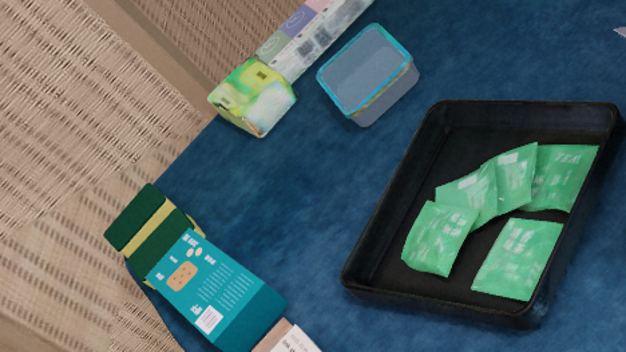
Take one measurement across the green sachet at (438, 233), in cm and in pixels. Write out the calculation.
True size ≈ 8.6 cm
Edges: (420, 271), (452, 206)
Apparent size = sqrt((452 - 420)^2 + (271 - 206)^2) = 72 px
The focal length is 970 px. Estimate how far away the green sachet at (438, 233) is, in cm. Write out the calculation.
Depth = focal length * true size / apparent size = 970 * 8.6 / 72 = 115.9 cm
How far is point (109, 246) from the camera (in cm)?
174.9
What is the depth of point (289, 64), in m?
1.456
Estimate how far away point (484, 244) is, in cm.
108.6
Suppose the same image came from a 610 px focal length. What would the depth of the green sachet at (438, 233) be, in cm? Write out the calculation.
Depth = focal length * true size / apparent size = 610 * 8.6 / 72 = 72.9 cm
